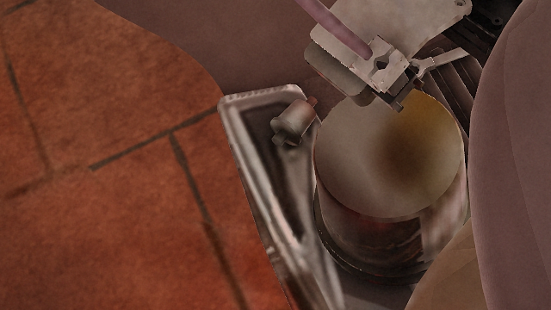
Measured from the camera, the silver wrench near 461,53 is 0.754 m away.
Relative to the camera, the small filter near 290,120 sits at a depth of 0.731 m.
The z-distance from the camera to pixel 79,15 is 1.286 m.
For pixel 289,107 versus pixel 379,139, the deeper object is pixel 289,107.
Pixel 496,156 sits 0.286 m from the camera.
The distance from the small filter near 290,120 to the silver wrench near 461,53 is 0.155 m.
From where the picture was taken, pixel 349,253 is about 0.678 m away.
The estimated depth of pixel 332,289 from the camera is 0.698 m.
